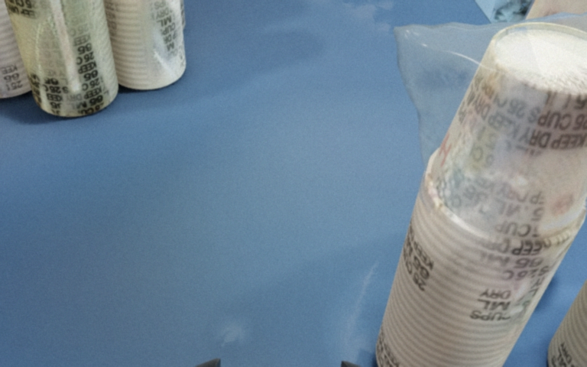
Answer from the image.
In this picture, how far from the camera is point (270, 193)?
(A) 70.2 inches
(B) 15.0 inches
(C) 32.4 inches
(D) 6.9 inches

B

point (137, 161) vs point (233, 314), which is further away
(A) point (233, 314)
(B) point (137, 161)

B

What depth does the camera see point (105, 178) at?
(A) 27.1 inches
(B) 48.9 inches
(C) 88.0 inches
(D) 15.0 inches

D

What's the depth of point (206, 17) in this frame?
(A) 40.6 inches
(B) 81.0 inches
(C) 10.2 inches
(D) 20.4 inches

D

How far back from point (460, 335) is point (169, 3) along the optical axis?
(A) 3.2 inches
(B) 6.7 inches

B

